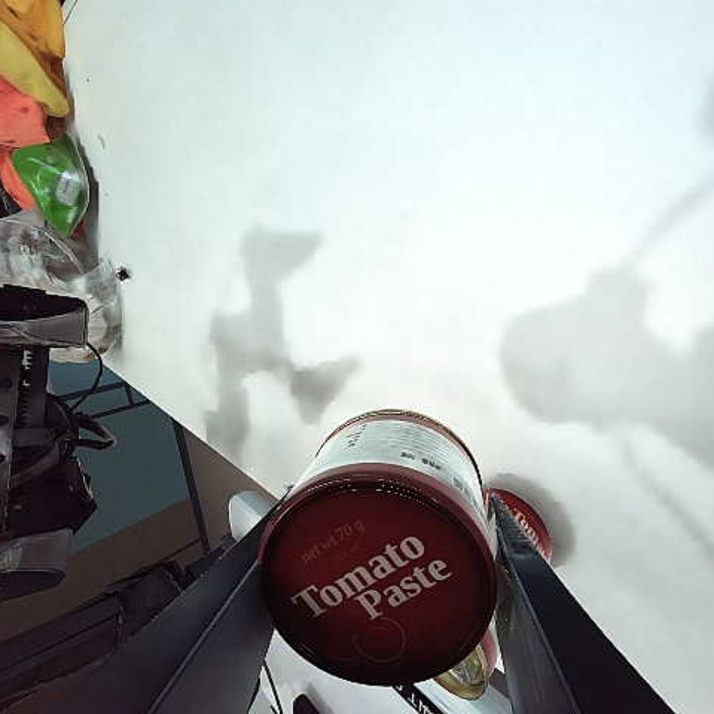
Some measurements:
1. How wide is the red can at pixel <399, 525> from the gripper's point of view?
Looks like 0.049 m.
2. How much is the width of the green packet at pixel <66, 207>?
That'd be about 0.091 m.
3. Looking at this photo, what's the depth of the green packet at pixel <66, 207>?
Somewhere near 0.545 m.
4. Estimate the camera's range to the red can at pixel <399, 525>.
Depth: 0.073 m.
